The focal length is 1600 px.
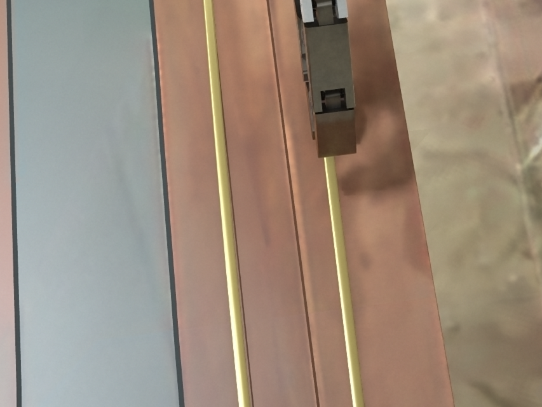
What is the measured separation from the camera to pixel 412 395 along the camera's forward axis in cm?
130.6

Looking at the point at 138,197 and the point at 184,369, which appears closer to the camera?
the point at 184,369

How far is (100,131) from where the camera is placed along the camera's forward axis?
1460 mm

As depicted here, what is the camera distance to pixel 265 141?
4.730 ft

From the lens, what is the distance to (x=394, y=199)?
4.598ft

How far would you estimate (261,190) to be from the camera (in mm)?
1416

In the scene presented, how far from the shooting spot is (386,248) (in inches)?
54.22

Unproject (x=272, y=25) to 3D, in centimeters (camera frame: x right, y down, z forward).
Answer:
(0.1, -16.7, 150.7)

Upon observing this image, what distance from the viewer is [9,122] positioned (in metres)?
1.473

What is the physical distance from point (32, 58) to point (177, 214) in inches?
8.89

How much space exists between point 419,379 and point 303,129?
0.266 meters

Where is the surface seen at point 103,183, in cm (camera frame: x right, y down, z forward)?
(-15.0, -1.8, 143.2)

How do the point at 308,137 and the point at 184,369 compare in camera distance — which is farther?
the point at 308,137

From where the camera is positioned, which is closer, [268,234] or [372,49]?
[268,234]

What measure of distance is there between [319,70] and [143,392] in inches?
11.93

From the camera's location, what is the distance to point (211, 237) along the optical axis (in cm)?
139.5

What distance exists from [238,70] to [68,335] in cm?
30.1
